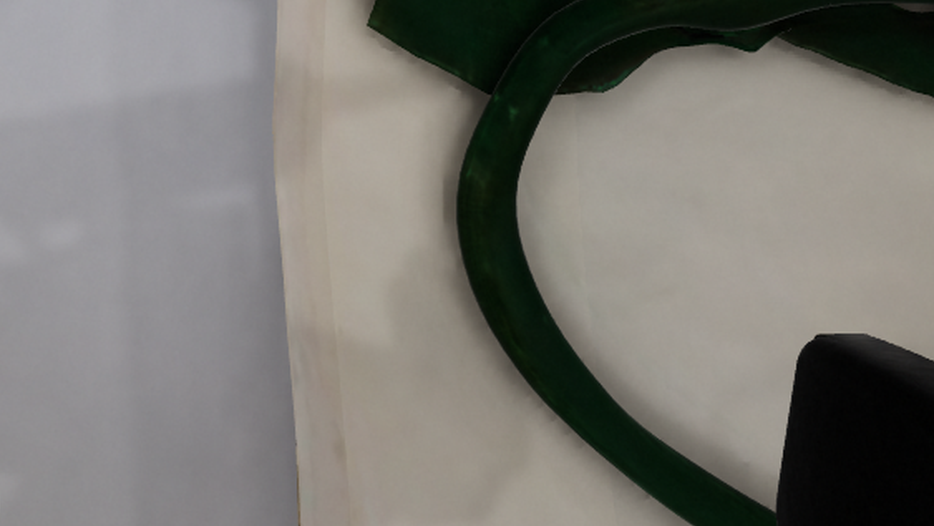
How far must the arm move sideways so the gripper is aligned with the spot at (x=817, y=213)? In m, please. Positive means right.

+0.129

Would you say the spot at (x=929, y=249) is left or right of the gripper?

right

What's the approach distance from the fingertips to the spot at (x=929, y=249)? In m, please.

0.181

